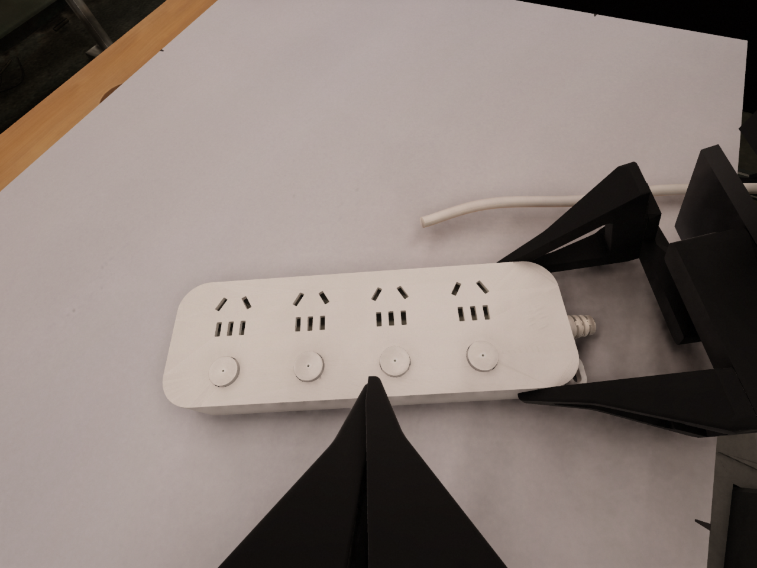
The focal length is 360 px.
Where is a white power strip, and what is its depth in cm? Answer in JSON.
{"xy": [294, 362], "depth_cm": 17.4}
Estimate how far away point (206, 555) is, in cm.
17.0
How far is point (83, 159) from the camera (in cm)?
29.4
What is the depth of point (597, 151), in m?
0.26
